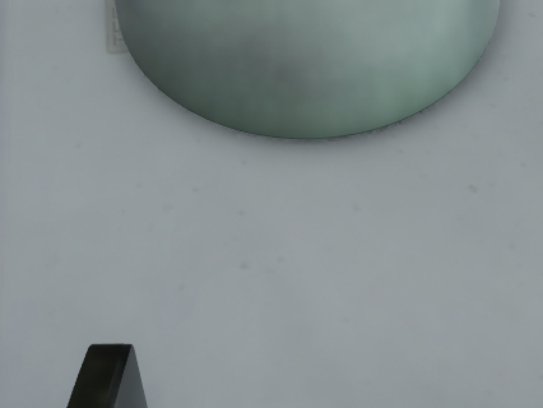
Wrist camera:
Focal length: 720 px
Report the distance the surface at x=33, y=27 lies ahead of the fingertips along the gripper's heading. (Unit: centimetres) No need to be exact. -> 16 centimetres
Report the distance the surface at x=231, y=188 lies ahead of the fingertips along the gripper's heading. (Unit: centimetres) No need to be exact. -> 10 centimetres
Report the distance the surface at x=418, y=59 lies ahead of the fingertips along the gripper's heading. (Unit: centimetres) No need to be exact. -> 12 centimetres
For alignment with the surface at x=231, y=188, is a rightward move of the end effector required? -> no
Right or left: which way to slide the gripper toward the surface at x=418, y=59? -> right
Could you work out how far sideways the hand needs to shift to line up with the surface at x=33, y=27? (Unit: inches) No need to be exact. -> left: 5 inches
